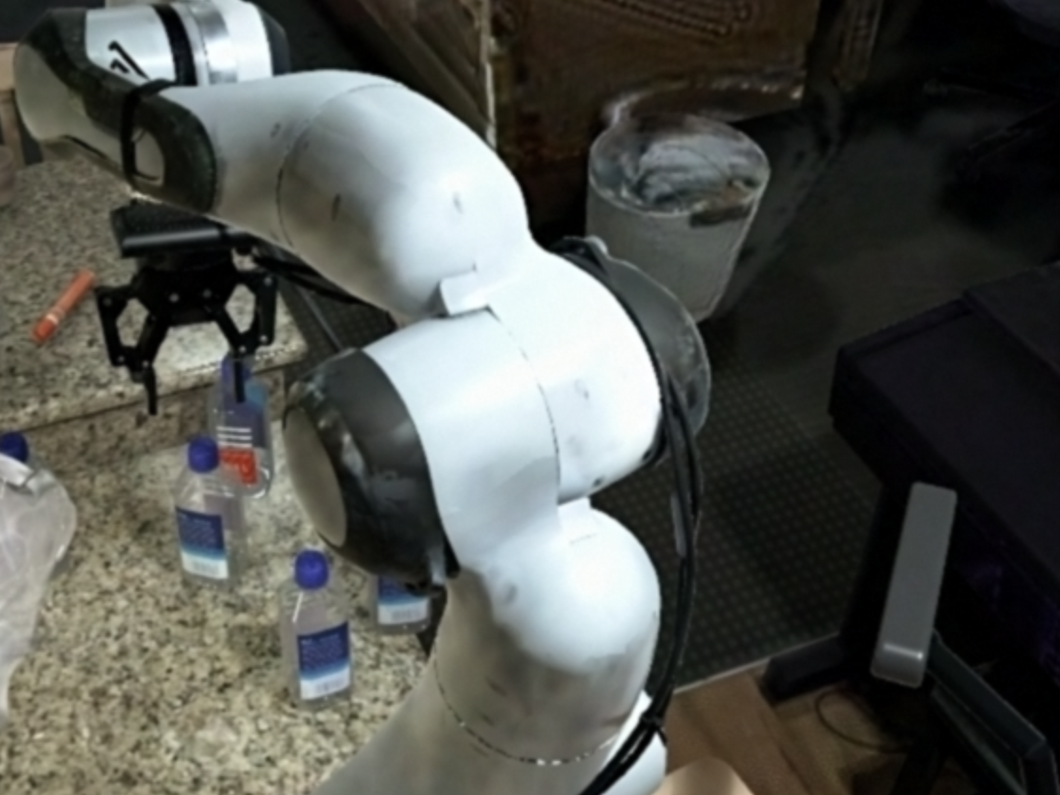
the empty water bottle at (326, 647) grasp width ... 0.2 ft.
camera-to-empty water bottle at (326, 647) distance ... 4.5 ft.
